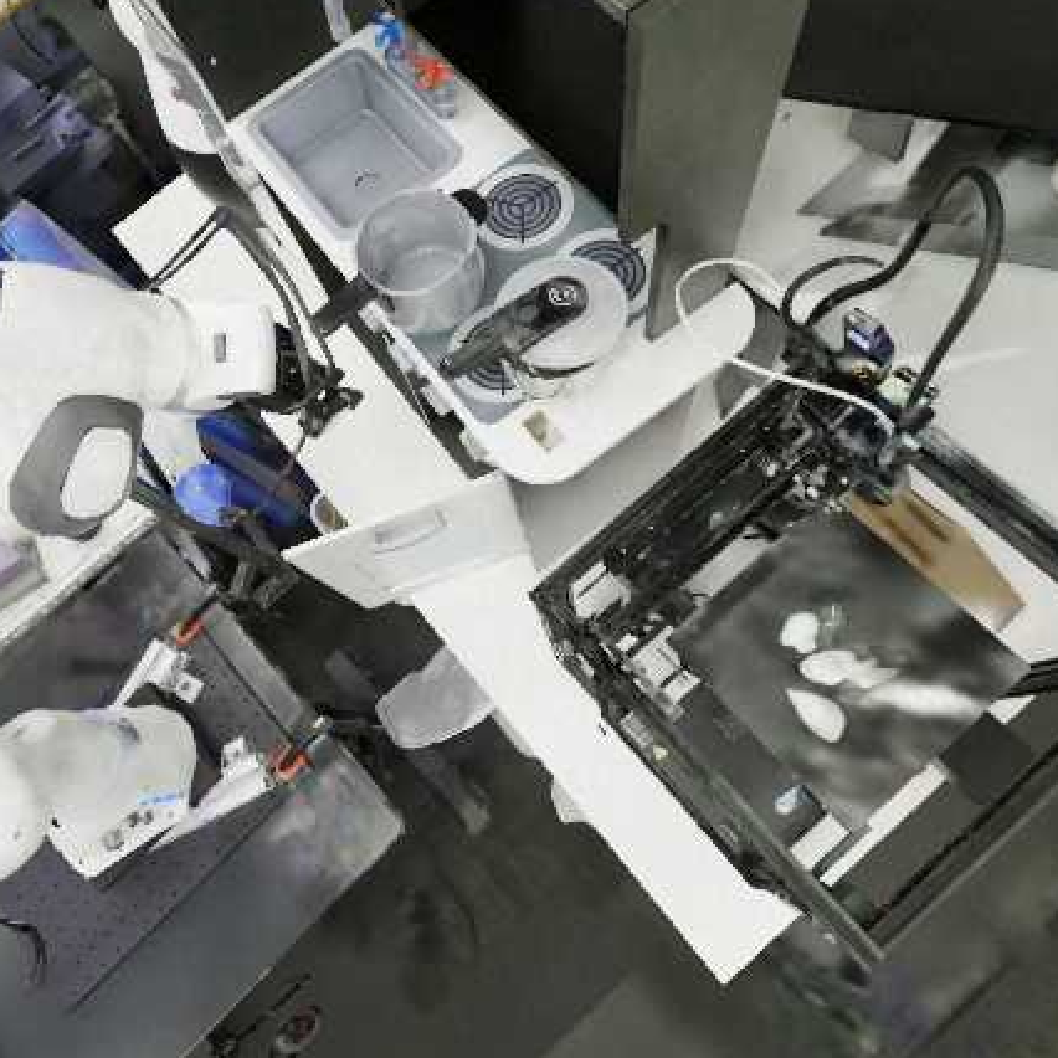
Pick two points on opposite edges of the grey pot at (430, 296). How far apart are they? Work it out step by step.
Real span ≈ 13.8 cm
Edge pixels: (401, 191), (401, 330)
Span in the image = 330 − 191 = 139 px
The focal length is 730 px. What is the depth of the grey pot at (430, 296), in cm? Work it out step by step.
Distance from the camera = focal length × real span / span in the image = 730 × 13.8 / 139 = 72.5 cm
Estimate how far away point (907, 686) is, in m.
0.684
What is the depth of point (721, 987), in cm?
174.1
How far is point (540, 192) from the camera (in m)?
0.819
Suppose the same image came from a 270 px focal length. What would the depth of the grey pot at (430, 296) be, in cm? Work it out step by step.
Distance from the camera = focal length × real span / span in the image = 270 × 13.8 / 139 = 26.8 cm
